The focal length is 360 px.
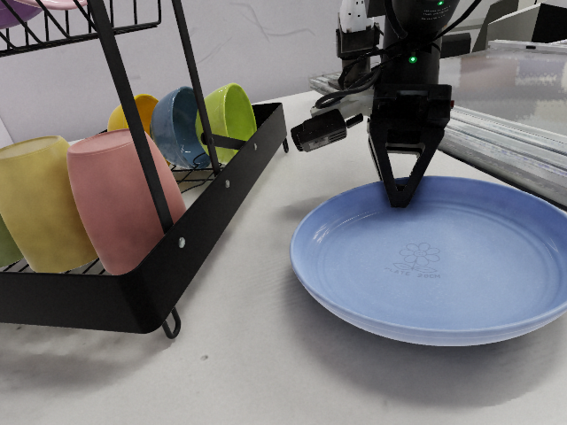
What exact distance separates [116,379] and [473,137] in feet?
1.56

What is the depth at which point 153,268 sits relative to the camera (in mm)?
239

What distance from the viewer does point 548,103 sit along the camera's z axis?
59.4 centimetres

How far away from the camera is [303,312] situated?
0.27 m

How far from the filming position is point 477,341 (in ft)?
0.62

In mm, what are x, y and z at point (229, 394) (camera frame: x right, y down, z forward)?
(-32, 110, 220)

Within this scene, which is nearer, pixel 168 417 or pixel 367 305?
pixel 168 417

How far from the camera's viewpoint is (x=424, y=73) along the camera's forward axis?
0.34 meters

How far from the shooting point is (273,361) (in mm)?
236

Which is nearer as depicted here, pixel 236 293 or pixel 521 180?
pixel 236 293

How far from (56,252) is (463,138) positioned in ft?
1.58

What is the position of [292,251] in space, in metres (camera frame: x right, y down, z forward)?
(0.007, 0.030, 0.279)

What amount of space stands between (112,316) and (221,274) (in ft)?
0.34

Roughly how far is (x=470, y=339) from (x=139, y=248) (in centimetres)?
23.3

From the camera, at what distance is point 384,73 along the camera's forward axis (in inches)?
14.14

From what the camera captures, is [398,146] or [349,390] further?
[398,146]

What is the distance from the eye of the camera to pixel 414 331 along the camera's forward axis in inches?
7.56
